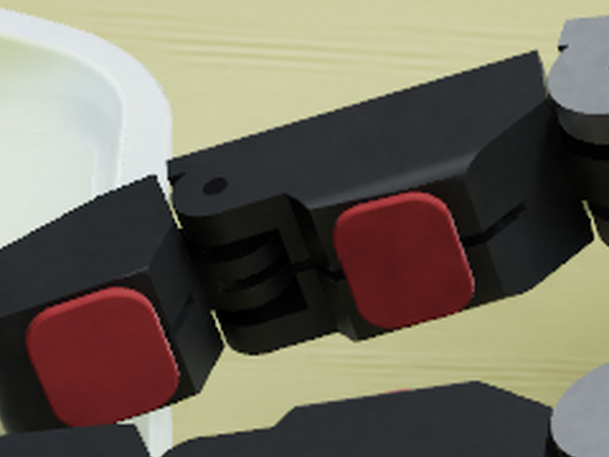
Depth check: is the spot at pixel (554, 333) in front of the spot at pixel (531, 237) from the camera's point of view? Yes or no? no
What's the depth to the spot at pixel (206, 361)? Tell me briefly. Depth: 1.19m.
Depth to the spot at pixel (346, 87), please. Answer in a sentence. Its depth is about 1.62m.
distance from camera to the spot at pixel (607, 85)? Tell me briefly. 1.17m, roughly.
